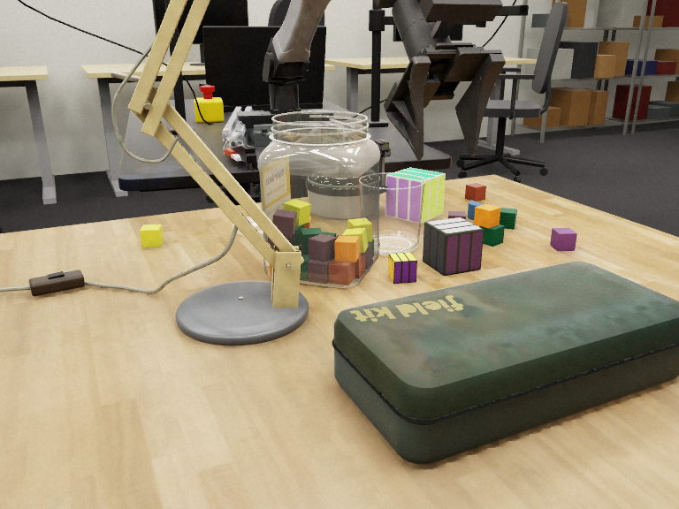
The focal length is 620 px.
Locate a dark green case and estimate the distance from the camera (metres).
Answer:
(457,398), 0.424 metres

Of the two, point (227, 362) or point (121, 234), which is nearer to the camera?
point (227, 362)

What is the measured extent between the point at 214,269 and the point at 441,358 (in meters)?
0.423

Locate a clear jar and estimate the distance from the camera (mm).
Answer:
(339, 211), 691 mm

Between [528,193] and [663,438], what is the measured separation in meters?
0.717

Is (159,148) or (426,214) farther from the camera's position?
(159,148)

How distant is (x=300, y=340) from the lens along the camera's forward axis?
614mm

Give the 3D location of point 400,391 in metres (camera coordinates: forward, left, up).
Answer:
(0.423, -0.042, -0.094)

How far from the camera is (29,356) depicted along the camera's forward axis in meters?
0.588

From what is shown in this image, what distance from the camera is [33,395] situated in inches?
20.74

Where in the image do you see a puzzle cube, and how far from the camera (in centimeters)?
(448, 246), 75.1 centimeters

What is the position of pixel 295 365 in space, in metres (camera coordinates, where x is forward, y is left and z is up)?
(0.569, 0.040, -0.102)

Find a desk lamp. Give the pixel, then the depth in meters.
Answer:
[264,319], 0.625 meters

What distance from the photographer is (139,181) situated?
1.082 metres

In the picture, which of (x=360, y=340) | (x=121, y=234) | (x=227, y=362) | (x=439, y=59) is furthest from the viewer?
(x=121, y=234)

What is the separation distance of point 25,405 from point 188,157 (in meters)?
0.253

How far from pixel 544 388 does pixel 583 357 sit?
0.134ft

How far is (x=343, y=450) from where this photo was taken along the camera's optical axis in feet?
1.497

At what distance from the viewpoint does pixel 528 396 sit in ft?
1.494

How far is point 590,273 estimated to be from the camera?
1.939 feet

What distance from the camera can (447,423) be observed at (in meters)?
0.428
